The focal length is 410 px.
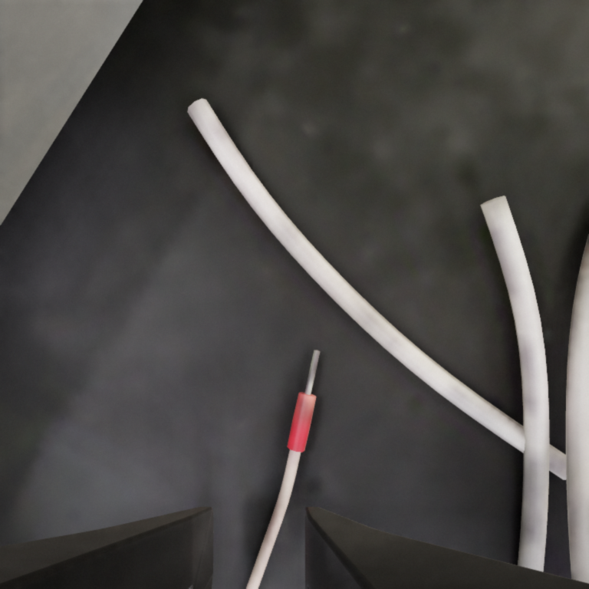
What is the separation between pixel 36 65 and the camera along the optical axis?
0.214 feet

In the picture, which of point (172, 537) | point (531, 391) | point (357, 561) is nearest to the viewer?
point (357, 561)

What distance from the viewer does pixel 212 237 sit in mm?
89

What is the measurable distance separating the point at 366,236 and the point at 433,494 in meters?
0.057

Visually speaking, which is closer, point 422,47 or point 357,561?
point 357,561

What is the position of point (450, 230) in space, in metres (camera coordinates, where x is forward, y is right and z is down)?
(0.089, 0.034, -0.014)

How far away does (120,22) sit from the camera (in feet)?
0.250

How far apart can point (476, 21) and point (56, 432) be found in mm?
128

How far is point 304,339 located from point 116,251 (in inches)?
1.78

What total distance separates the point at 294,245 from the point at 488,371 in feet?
0.164

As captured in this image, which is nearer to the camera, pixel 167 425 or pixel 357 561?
pixel 357 561

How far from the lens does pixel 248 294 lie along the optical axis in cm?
8.9

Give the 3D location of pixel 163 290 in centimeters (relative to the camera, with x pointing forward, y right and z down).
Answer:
(8.9, -2.8, -0.1)

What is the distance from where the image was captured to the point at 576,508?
77mm

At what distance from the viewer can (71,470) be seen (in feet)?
0.289

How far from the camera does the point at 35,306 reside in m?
0.089

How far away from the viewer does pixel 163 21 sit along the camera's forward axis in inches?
3.54
